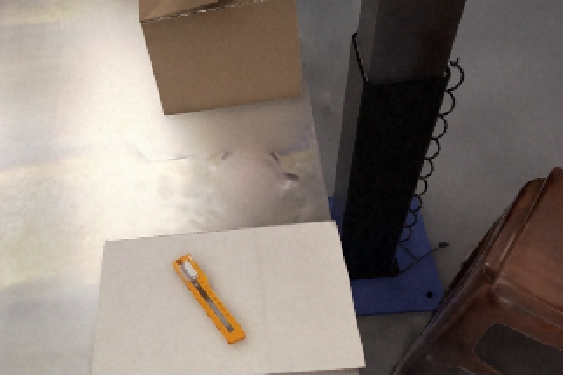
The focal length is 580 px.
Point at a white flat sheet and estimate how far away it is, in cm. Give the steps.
Pixel: (150, 307)
Edges: (97, 312), (352, 293)
Apparent span = sqrt((352 - 97)^2 + (312 - 293)^2) = 256 px
Actual span ≈ 36.4 cm
Depth = focal length * actual span / apparent span = 580 * 36.4 / 256 = 82.5 cm
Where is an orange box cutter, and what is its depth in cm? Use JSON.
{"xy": [196, 276], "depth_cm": 83.9}
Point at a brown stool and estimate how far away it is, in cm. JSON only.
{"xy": [532, 281], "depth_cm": 97.9}
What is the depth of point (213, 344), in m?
0.79
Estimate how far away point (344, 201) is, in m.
1.47
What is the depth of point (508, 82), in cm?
210.5
